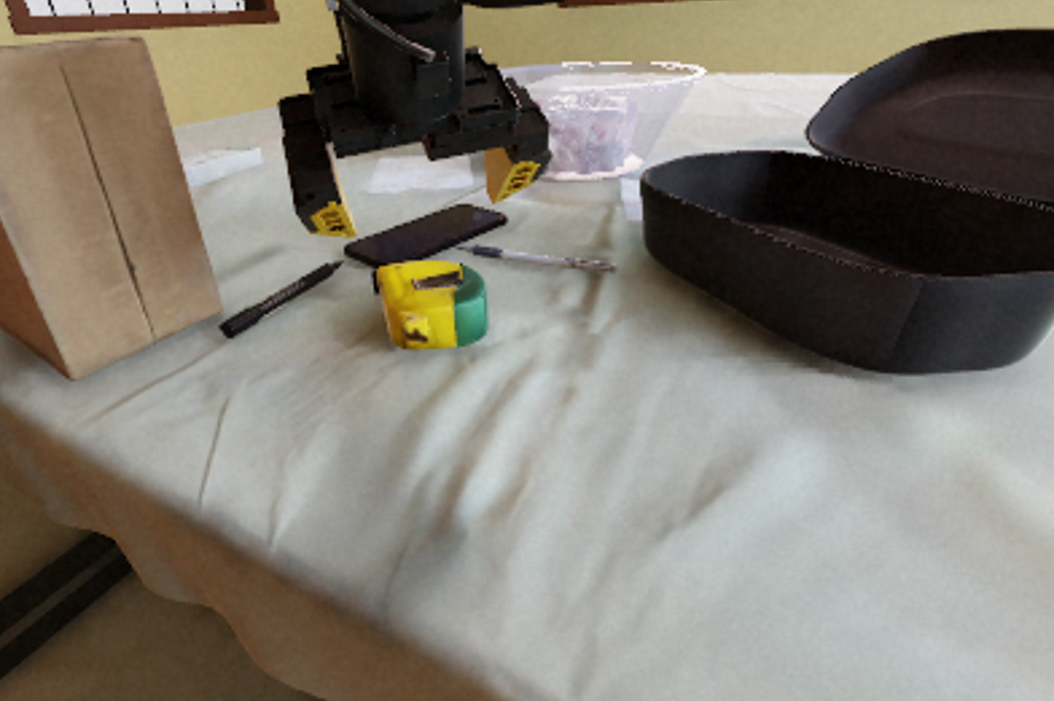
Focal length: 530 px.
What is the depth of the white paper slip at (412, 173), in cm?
78.2
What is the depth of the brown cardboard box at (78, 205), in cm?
31.8
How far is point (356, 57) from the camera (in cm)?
24.7
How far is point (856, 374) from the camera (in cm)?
32.8
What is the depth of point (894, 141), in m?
0.509
